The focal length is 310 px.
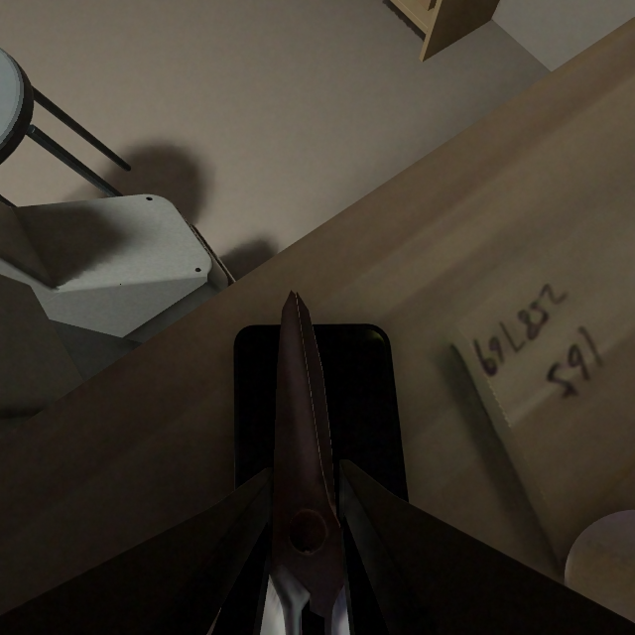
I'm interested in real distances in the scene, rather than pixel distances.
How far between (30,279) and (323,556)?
523 mm

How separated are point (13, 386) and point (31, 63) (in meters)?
1.563

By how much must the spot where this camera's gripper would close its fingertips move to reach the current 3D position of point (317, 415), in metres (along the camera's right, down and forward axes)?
(0.003, -0.020, 0.000)

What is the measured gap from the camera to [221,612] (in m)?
0.065

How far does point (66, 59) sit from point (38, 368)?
1.489 meters

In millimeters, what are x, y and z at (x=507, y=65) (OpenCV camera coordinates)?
(691, -914, 1125)

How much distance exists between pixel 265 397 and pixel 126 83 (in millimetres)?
1464

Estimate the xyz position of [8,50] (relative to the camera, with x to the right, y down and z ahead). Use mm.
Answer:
(-1144, -989, 1145)

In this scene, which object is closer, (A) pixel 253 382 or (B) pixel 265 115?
(A) pixel 253 382

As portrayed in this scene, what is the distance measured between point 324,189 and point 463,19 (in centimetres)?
78.6

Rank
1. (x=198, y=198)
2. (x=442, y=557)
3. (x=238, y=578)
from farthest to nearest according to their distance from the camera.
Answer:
(x=198, y=198) > (x=238, y=578) > (x=442, y=557)

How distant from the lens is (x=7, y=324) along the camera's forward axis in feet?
0.854

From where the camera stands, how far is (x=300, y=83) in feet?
3.637

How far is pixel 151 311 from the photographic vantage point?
556 mm

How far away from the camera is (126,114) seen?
108.0 cm

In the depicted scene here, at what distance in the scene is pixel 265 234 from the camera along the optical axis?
0.978 metres

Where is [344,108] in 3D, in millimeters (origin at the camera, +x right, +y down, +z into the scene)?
(96, -732, 1084)

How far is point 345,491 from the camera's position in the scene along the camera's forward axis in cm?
7.1

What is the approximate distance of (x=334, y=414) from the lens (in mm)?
137

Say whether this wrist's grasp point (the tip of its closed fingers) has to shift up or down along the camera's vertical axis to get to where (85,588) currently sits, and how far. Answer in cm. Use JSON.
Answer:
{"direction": "up", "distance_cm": 2.0}

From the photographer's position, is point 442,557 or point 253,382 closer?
point 442,557

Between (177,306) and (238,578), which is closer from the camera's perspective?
(238,578)

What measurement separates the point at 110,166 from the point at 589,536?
1.351 m

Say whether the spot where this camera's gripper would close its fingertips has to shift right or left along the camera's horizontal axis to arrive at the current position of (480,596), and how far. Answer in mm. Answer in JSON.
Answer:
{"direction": "right", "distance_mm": 18}

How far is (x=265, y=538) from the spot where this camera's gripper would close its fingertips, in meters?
0.019

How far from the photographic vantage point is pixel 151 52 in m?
1.141

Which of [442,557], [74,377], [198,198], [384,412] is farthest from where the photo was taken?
[198,198]
